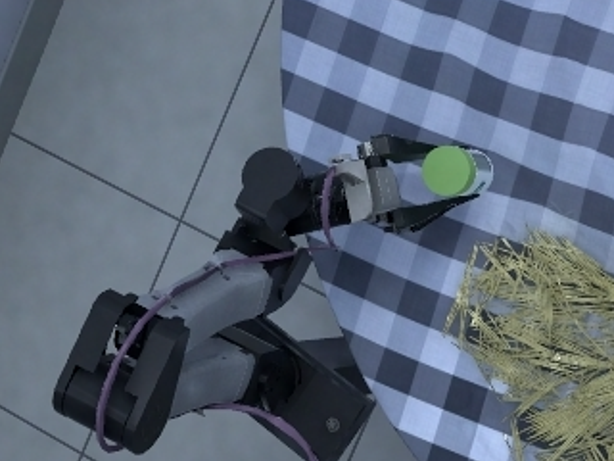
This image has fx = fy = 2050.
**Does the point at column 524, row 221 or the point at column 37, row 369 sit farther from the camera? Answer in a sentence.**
The point at column 37, row 369 is the farther one.

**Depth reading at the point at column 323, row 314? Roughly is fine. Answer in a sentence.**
Its depth is about 3.0m.

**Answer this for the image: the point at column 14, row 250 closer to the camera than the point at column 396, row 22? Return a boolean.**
false

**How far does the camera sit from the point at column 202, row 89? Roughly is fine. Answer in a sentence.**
The camera is 3.1m from the point at column 202, row 89.

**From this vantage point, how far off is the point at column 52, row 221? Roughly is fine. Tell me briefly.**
3.2m.

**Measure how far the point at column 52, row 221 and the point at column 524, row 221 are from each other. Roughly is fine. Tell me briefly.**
Around 1.2m, point to point.

